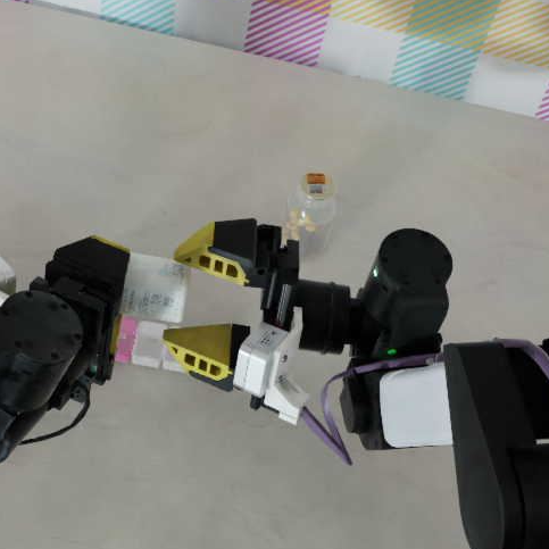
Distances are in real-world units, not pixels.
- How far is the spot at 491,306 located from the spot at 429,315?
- about 13.3 in
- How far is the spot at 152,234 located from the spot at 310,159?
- about 8.0 in
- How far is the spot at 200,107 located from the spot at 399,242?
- about 18.1 in
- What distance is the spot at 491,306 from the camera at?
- about 44.8 in
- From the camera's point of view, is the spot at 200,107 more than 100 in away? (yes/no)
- no
